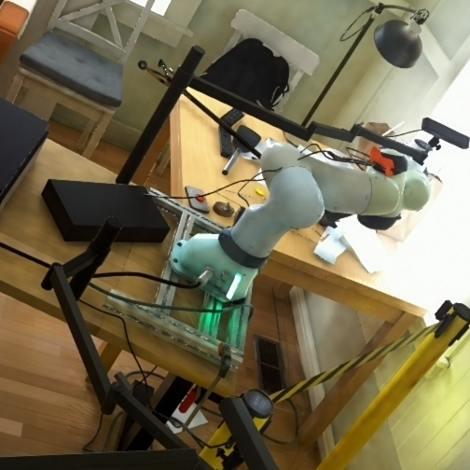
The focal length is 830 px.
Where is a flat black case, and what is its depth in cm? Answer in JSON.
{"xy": [84, 217], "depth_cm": 200.4}
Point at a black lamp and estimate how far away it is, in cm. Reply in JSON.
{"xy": [401, 47], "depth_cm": 316.3}
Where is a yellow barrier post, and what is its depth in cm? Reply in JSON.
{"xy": [407, 379], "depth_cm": 231.9}
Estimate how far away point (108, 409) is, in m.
1.425
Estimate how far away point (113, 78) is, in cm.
347.2
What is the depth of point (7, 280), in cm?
178.3
